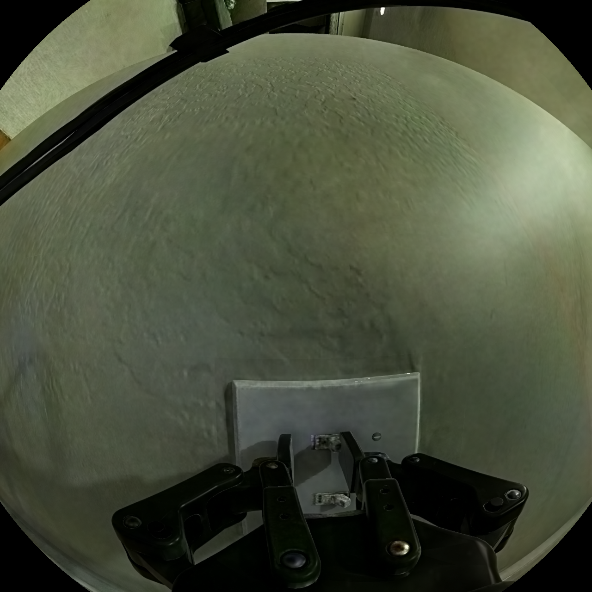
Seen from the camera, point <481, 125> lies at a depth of 21.5 centimeters.
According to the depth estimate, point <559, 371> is 14.5 centimeters from the camera.
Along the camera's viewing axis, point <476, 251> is 17.1 centimeters out.
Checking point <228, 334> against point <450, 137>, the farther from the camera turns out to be point <450, 137>.
